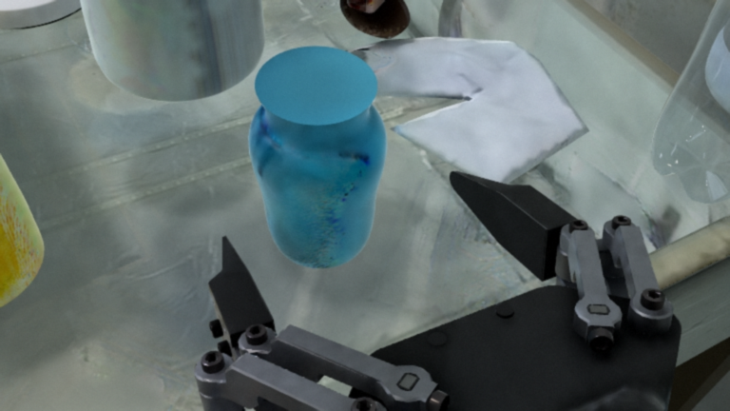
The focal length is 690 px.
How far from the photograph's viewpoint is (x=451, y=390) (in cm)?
15.8

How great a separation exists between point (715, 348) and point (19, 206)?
51.3 centimetres

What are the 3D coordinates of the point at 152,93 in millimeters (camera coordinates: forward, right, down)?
(356, -110, -58)

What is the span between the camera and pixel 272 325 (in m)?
0.186

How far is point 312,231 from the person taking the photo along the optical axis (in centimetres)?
27.7

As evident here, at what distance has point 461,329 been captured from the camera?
174mm

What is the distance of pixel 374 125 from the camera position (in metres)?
0.262

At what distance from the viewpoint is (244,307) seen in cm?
19.0

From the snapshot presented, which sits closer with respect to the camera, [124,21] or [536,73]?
[124,21]

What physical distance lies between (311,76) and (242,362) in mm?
126

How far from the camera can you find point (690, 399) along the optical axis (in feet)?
1.981

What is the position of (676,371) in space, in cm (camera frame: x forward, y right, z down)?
(60.0, 27.2, 14.5)

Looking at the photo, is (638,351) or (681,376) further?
(681,376)

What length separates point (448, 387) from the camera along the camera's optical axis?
6.24 inches

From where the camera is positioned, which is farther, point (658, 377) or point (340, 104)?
point (340, 104)

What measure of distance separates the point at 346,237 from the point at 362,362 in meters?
0.130

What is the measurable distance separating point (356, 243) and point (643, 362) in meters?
0.152
